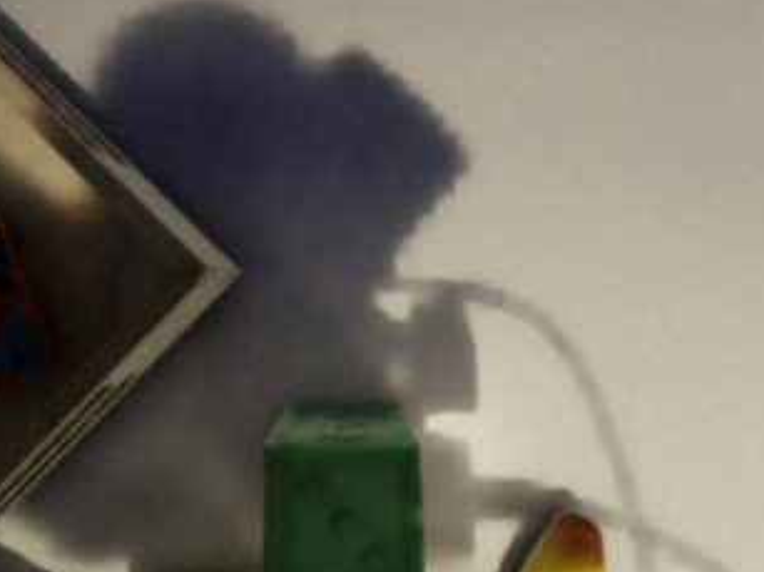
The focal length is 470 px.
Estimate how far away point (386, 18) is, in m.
0.236
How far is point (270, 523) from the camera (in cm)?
16.0
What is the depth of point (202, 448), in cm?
21.4
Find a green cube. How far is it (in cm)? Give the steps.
Location: (329, 456)
Endpoints: (263, 509), (422, 509)
Span in the image = 422 − 263 = 159 px
Physical span ≈ 5.4 cm
Distance = focal length × physical span / span in the image = 470 × 5.4 / 159 = 16.0 cm
